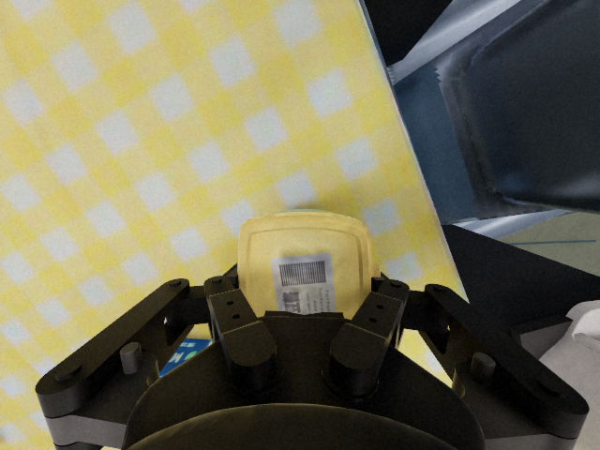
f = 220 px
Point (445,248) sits 19.1 centimetres from the camera.
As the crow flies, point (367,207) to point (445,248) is 7.9 centimetres.
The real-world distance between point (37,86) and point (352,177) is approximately 25.9 centimetres.
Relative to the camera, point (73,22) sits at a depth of 16.1 centimetres.
